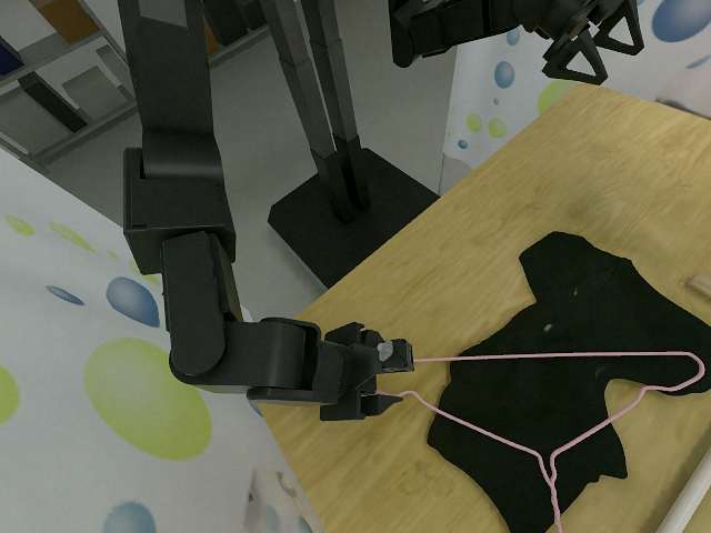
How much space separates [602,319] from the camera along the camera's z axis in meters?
0.392

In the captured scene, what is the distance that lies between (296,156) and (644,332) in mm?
1803

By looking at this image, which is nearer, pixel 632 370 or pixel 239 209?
pixel 632 370

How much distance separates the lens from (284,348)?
261 mm

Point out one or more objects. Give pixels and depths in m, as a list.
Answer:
- pink wire hanger (519, 355): 0.355 m

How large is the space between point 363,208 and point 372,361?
967 mm

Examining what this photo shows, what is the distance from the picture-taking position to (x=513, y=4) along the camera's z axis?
0.473 metres

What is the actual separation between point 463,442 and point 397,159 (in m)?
1.549

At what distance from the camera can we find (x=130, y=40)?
1.028 ft

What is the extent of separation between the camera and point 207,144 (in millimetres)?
381

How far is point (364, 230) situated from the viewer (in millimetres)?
1154

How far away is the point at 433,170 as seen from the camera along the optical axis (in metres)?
1.566

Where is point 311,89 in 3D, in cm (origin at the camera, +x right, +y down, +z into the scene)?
(-11.0, -44.2, 70.2)

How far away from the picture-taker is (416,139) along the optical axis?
170.0cm

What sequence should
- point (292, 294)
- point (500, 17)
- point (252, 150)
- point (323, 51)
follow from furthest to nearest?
point (252, 150) > point (292, 294) > point (323, 51) > point (500, 17)

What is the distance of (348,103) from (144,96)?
0.571m

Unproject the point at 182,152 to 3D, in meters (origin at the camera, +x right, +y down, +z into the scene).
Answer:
(-0.217, -0.143, 0.354)

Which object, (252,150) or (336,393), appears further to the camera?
(252,150)
